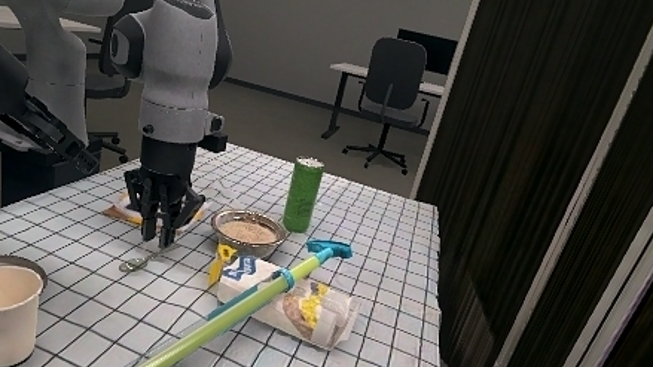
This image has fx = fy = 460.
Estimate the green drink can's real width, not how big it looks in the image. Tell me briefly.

The real-world width of the green drink can is close to 5.4 centimeters.

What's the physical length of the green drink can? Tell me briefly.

The longest side of the green drink can is approximately 14.6 centimeters.

